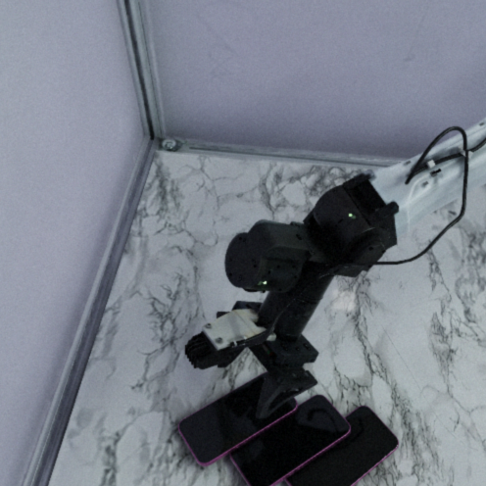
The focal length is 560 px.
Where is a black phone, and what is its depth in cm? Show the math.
Position in the image: (267, 469)
Opposite edges: (242, 476), (337, 411)
Apparent size = √((337 − 242)² + (476 − 411)²) = 115 px
Physical size ≈ 14.7 cm
Distance = focal length × physical size / apparent size = 560 × 14.7 / 115 = 71.6 cm
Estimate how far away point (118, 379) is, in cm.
75.4
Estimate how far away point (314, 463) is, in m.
0.686
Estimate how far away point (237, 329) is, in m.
0.604
